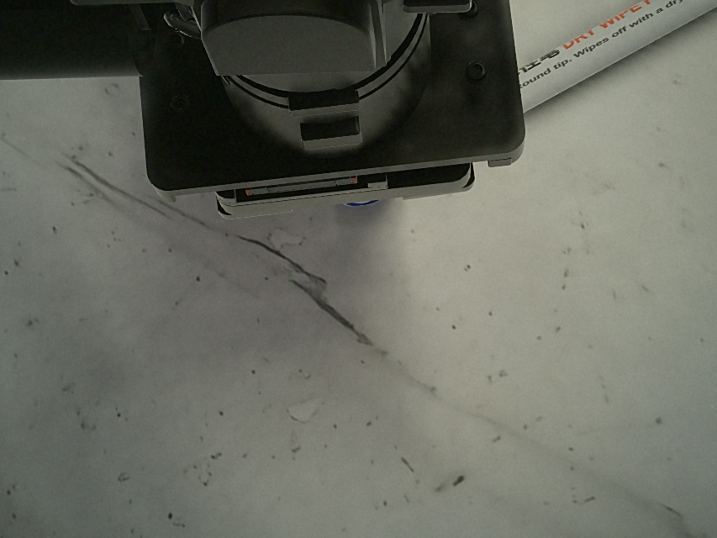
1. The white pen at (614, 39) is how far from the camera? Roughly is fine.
Around 63 cm
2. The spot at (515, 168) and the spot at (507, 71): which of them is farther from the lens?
The spot at (515, 168)
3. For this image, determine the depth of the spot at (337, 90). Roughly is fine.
Around 47 cm
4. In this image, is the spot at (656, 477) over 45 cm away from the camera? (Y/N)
Y
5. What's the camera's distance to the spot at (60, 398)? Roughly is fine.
Around 63 cm
